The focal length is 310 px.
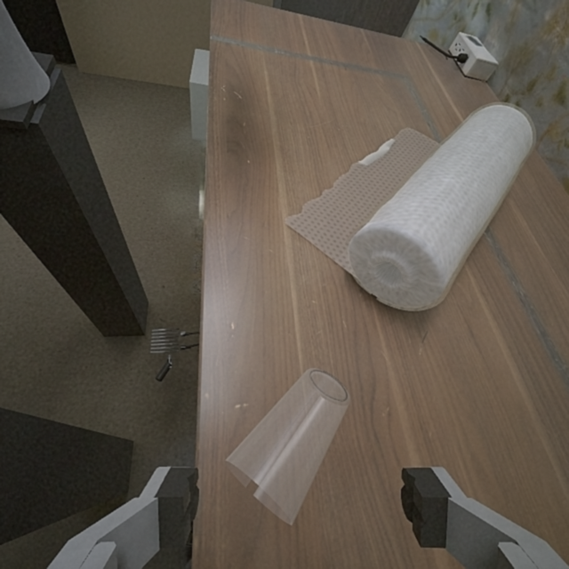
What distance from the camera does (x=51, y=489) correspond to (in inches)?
18.65

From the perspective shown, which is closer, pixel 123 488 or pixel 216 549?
pixel 216 549

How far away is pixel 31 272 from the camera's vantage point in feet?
3.930

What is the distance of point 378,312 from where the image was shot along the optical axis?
0.397m

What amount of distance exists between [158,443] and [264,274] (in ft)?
2.996

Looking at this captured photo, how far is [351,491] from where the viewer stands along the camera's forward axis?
292 millimetres

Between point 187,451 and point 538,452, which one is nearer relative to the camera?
point 538,452

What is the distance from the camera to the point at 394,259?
33.6 cm

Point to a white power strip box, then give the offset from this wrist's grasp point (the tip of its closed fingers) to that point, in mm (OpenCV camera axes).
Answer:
(474, 64), offset (485, -645, 676)

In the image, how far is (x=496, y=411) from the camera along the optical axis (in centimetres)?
36.5

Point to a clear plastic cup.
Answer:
(309,406)

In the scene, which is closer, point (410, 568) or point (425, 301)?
point (410, 568)

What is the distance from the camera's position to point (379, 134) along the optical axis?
1.968 feet

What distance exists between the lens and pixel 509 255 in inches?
19.99

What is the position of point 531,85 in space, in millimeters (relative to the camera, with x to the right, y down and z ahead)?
(563, -454, 703)

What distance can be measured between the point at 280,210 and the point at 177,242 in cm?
107.6

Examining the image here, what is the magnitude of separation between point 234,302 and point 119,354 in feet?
3.162

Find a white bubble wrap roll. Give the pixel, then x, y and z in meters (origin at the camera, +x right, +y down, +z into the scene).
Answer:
(424,216), at (0.148, -0.072, 0.325)

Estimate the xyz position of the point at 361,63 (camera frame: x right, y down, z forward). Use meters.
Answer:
(0.183, -0.526, 0.733)

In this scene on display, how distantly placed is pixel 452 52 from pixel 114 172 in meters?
1.473
